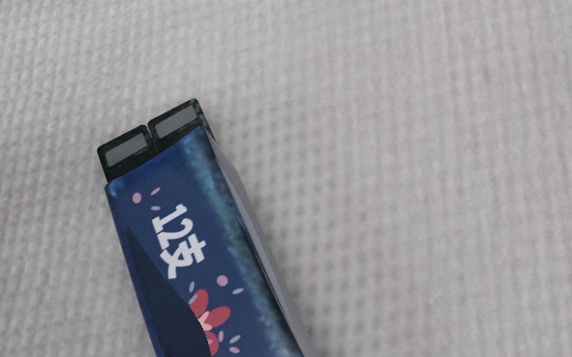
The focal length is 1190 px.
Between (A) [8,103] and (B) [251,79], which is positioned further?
(A) [8,103]

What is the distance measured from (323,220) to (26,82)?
0.779 ft

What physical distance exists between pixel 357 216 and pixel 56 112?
21.6 centimetres

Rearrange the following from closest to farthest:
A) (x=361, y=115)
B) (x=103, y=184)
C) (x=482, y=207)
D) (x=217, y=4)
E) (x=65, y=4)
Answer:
(x=482, y=207)
(x=361, y=115)
(x=103, y=184)
(x=217, y=4)
(x=65, y=4)

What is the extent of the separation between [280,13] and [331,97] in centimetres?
7.5

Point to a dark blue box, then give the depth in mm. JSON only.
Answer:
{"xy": [208, 277], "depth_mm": 518}

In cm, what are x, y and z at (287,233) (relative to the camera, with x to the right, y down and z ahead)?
(0.1, 2.7, 58.8)

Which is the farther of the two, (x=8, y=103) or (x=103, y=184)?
(x=8, y=103)

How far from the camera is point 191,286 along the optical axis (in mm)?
519

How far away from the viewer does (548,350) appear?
50.3 cm

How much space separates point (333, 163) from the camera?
60.1 centimetres

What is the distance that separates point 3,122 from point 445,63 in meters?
0.271

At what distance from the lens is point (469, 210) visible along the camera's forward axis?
556 millimetres

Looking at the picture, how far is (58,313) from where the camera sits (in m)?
0.613

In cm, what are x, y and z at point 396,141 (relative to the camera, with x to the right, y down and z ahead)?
(5.5, -1.8, 59.4)

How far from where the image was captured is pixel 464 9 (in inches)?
24.63

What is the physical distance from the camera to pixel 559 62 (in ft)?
1.917

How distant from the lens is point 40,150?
68.4 centimetres
